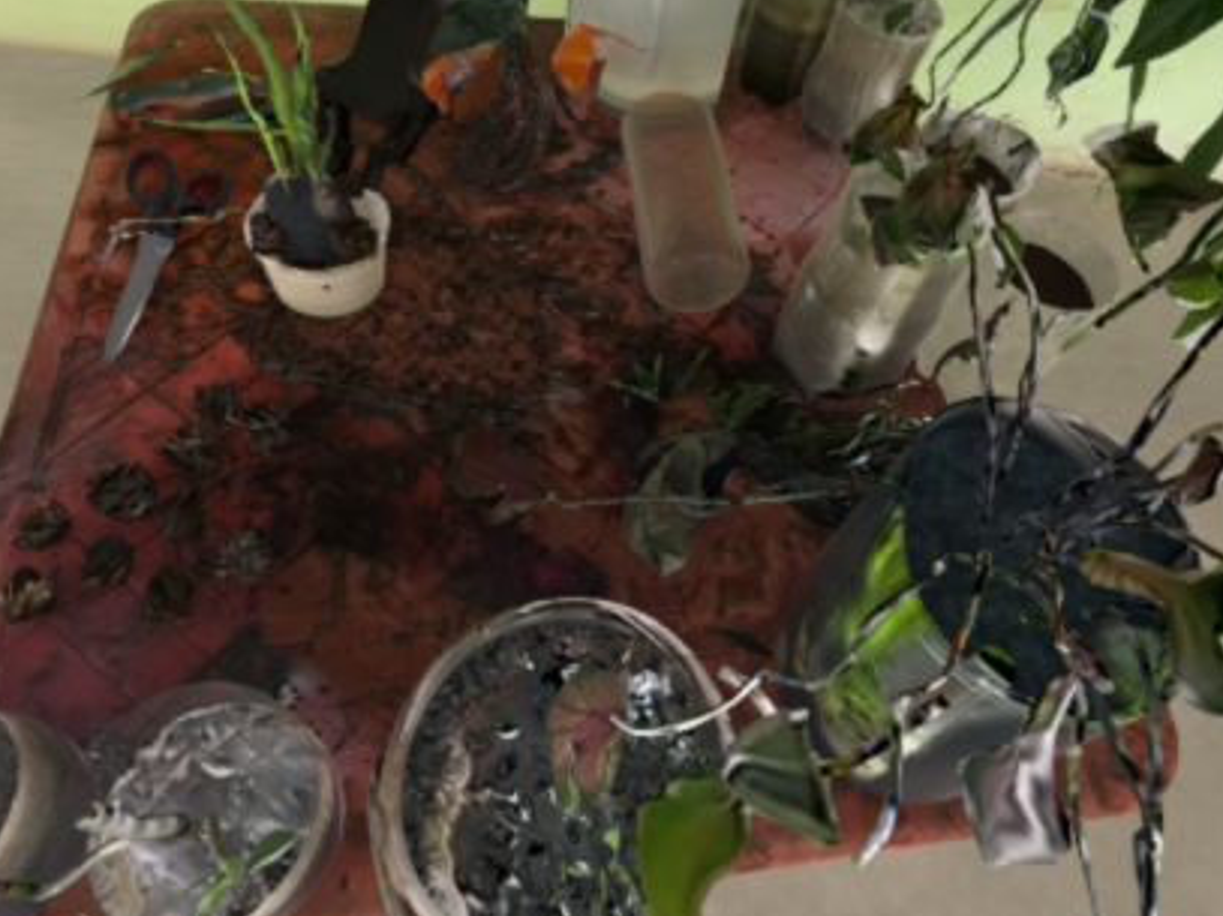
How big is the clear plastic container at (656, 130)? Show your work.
True size: about 20.3 cm
Edges: (653, 93), (707, 311)
Size in pixels = sqrt((707 - 653)^2 + (311 - 93)^2) = 225 px
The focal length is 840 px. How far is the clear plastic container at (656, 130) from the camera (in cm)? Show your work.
Depth = focal length * true size / size in pixels = 840 * 20.3 / 225 = 75.8 cm
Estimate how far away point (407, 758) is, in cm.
40.8
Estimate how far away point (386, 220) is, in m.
0.635
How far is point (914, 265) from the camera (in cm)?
53.9
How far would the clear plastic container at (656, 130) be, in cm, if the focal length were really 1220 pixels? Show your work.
Depth = focal length * true size / size in pixels = 1220 * 20.3 / 225 = 110.1 cm
